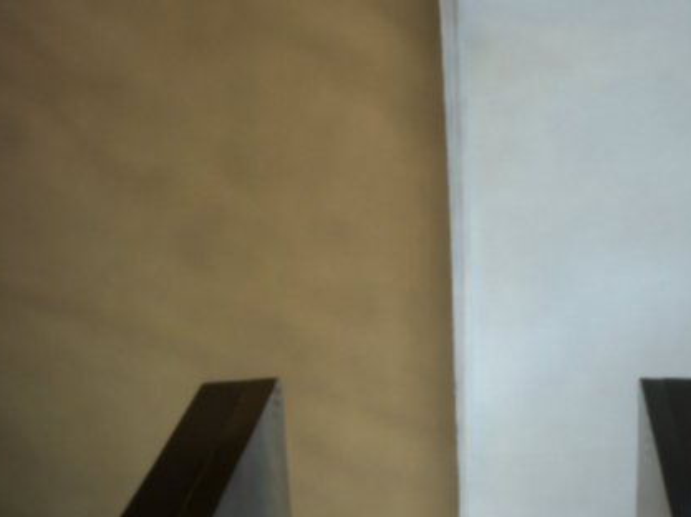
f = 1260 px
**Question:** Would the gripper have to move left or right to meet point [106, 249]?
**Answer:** left

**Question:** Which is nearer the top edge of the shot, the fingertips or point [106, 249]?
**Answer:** point [106, 249]

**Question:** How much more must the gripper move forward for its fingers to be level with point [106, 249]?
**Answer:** approx. 9.7cm

